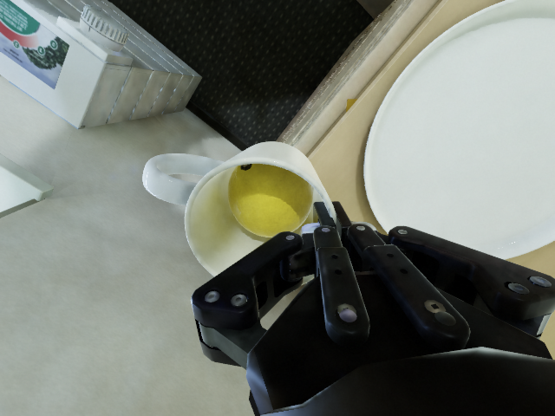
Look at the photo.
* **point <328, 379> distance to camera:** 6cm.
* **point <79, 11> z-depth:** 48cm.
* **straight-line distance point <220, 29> to point <100, 348>:** 96cm.
* **point <355, 9> camera depth:** 81cm.
